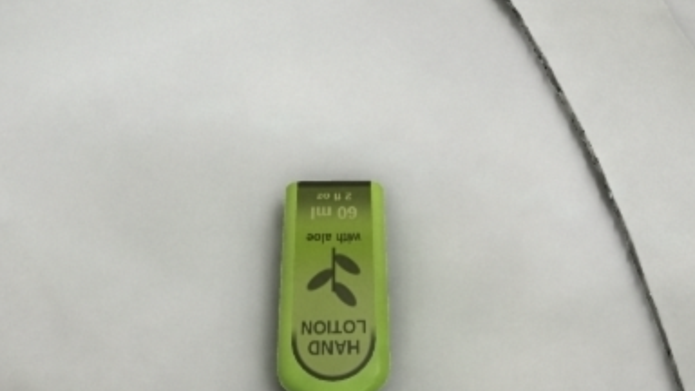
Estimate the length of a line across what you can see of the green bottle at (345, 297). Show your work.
True size ≈ 4.1 cm
Endpoints: (280, 297), (388, 297)
Apparent size = 388 - 280 = 108 px
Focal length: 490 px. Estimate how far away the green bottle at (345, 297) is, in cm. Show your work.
Depth = focal length × true size / apparent size = 490 × 4.1 / 108 = 18.6 cm
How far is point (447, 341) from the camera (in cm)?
19.4
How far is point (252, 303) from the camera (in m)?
0.20
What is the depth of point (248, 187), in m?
0.22
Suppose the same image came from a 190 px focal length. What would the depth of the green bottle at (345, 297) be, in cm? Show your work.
Depth = focal length × true size / apparent size = 190 × 4.1 / 108 = 7.2 cm
